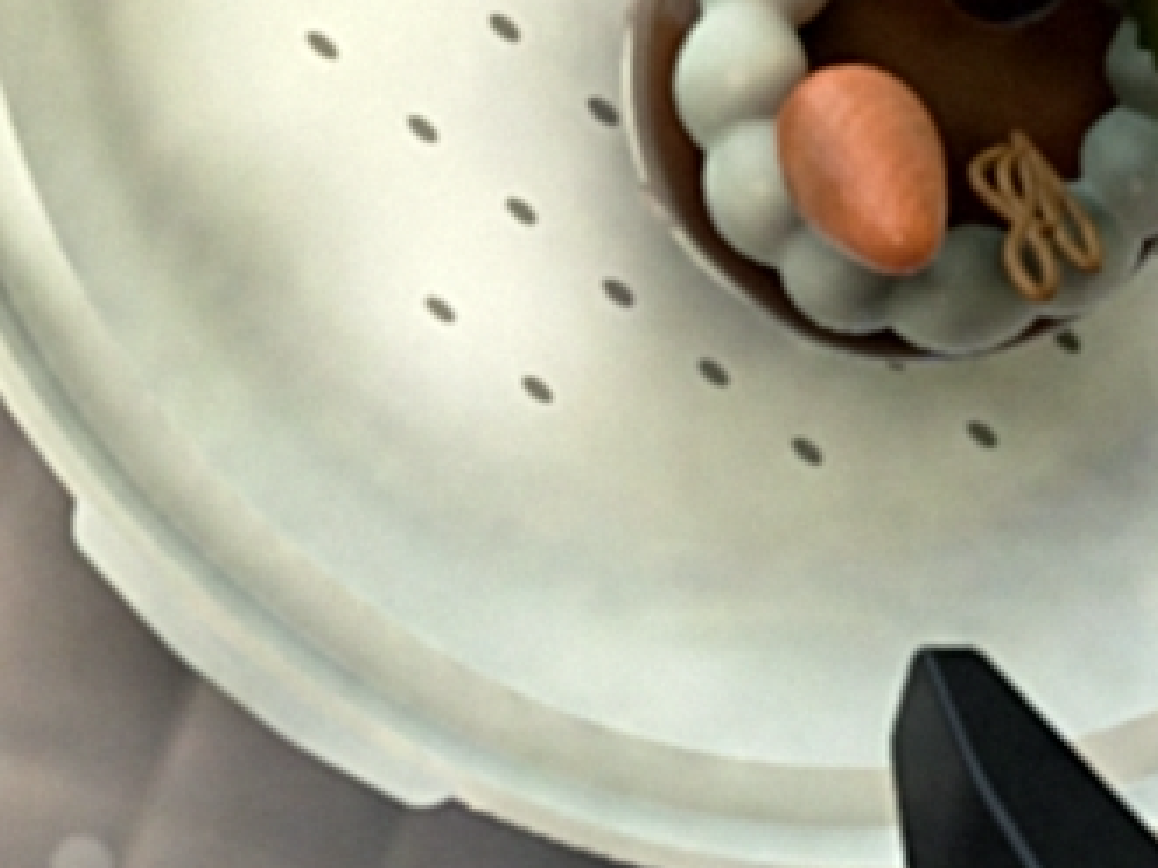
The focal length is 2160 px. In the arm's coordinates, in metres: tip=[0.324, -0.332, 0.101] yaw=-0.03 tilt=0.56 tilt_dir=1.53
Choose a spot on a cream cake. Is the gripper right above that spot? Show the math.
Cream cake: at (932, 162)
Going straight down, the gripper lands at: (274, 429)
Gap right in the image ~ 0.066 m
Gap up in the image ~ 0.034 m
Image right, in the arm's axes = (cos(yaw), sin(yaw)) = (cos(-0.03), sin(-0.03)) = (1.000, -0.030)
Image up, in the arm's axes = (-sin(yaw), cos(yaw)) = (0.030, 1.000)
Move = gap right * image right + gap up * image up = 0.066 * (1.000, -0.030) + 0.034 * (0.030, 1.000) = (0.067, 0.032) m
Target = tip + move = (0.324, -0.332) + (0.067, 0.032) = (0.391, -0.300) m
Length of the move = sqrt(0.067**2 + 0.032**2) = 0.074 m
Lined up (within 0.02 m)? 0.074 >= 0.02, so no
